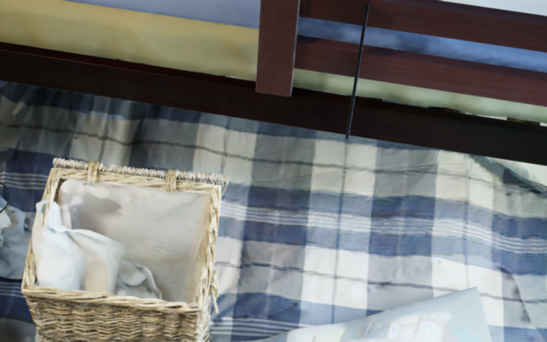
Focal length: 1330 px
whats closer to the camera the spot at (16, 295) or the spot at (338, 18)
spot at (338, 18)
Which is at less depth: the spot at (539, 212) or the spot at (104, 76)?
spot at (104, 76)
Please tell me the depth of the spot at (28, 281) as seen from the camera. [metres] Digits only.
2.66
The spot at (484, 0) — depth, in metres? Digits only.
2.44
